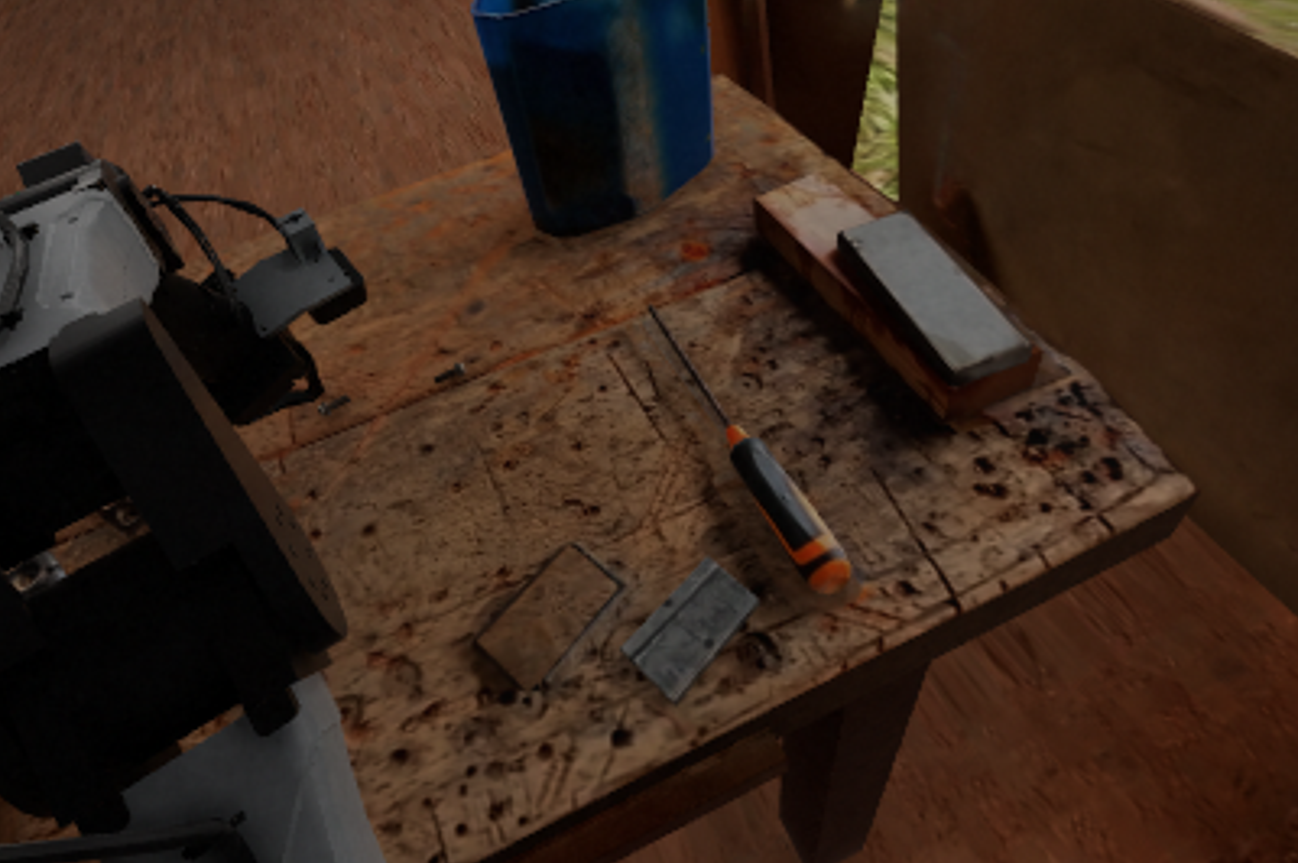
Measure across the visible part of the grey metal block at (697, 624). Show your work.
True size ~ 8.4 cm
Opposite edges: (647, 678), (739, 580)
Size in the image = sqrt((739 - 647)**2 + (678 - 580)**2) = 134 px
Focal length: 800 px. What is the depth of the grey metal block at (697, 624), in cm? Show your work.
Depth = focal length * true size / size in the image = 800 * 8.4 / 134 = 50.1 cm
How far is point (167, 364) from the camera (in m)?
0.223
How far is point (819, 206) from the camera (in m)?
0.709
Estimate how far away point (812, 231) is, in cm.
68.6
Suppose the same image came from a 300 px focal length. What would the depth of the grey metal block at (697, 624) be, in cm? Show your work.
Depth = focal length * true size / size in the image = 300 * 8.4 / 134 = 18.8 cm
